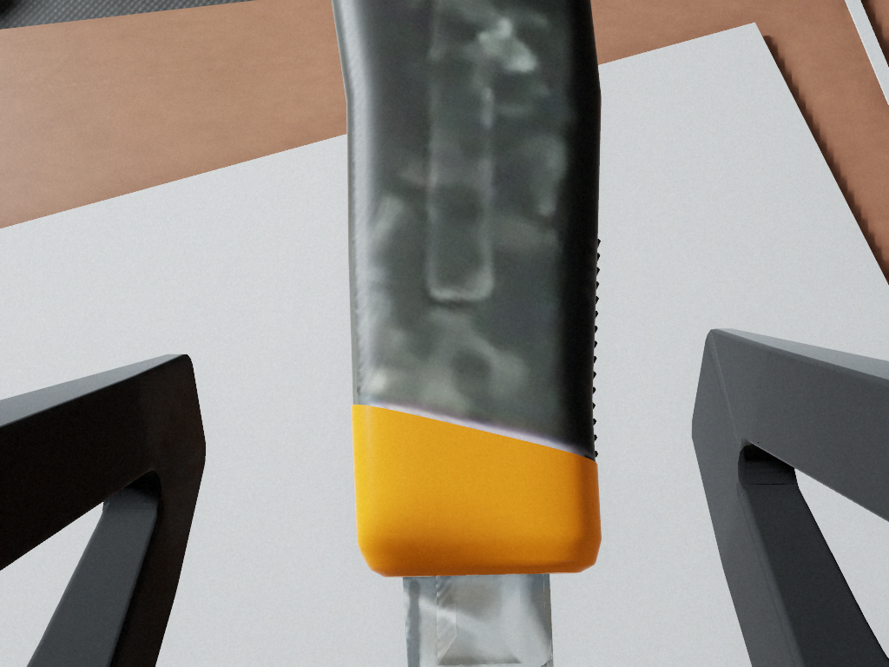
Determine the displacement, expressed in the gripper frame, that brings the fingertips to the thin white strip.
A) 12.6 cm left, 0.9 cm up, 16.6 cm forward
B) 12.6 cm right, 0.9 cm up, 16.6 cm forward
B
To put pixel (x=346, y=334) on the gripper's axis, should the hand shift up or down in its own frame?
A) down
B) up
A
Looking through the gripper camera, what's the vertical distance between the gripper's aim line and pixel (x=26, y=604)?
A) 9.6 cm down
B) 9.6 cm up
A
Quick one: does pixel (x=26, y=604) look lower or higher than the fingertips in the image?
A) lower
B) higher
A
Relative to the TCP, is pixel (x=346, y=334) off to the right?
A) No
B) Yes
A
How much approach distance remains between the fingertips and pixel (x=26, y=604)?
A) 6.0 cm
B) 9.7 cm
A
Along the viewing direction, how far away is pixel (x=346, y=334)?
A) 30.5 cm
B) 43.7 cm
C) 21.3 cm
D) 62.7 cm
C
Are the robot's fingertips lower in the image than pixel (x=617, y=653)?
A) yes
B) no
B
